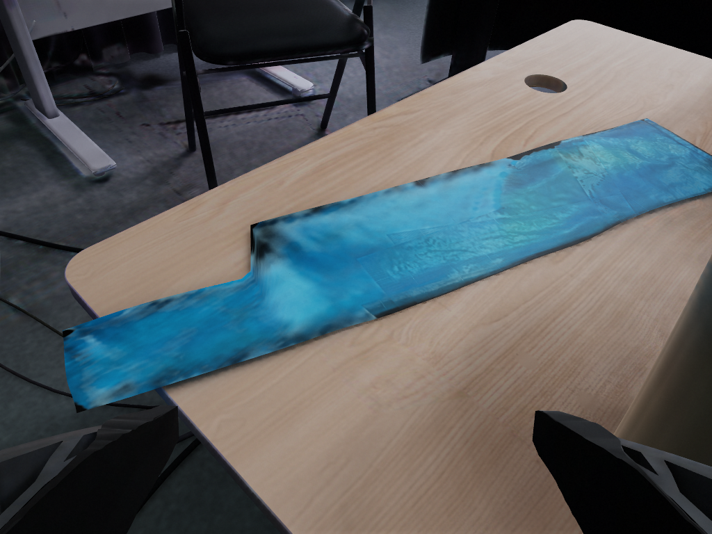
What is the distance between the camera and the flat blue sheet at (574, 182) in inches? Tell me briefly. 18.9 in, roughly.
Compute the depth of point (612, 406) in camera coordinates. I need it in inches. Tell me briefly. Close to 12.5 in.
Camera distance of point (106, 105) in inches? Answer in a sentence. The depth is 69.0 in.
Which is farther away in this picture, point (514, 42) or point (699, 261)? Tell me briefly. Point (514, 42).
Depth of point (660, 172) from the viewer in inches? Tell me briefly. 19.7 in or so.
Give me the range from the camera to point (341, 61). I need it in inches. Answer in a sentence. I'd say 55.5 in.
